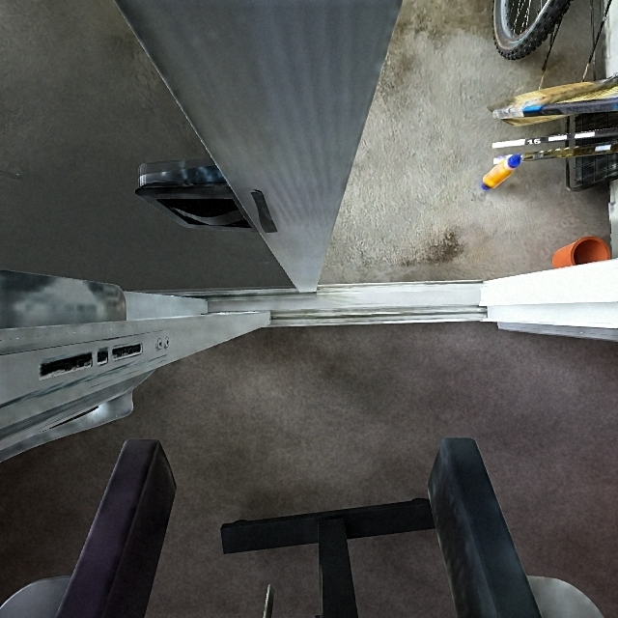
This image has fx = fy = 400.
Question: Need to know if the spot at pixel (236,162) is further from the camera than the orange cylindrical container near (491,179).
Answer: no

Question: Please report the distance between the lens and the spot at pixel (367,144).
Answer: The camera is 1.35 m from the spot at pixel (367,144).

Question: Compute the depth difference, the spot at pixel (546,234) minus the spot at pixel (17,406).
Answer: About 1.18 m further away.

